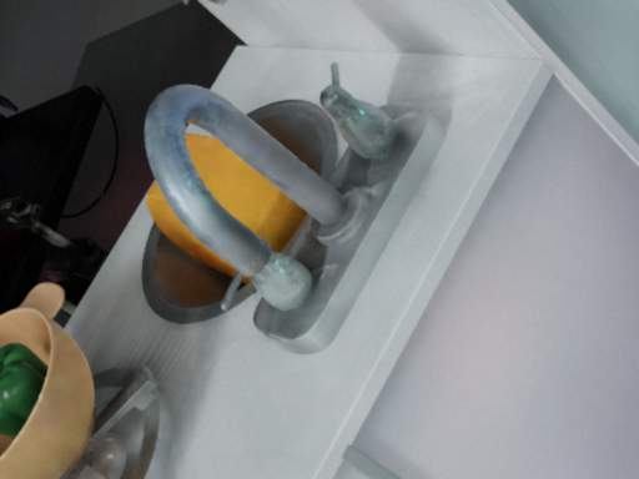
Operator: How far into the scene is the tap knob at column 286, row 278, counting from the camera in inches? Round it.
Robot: ~30 in.
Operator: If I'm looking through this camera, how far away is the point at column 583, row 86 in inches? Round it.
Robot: ~32 in.
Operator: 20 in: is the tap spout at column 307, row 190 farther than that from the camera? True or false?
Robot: True.
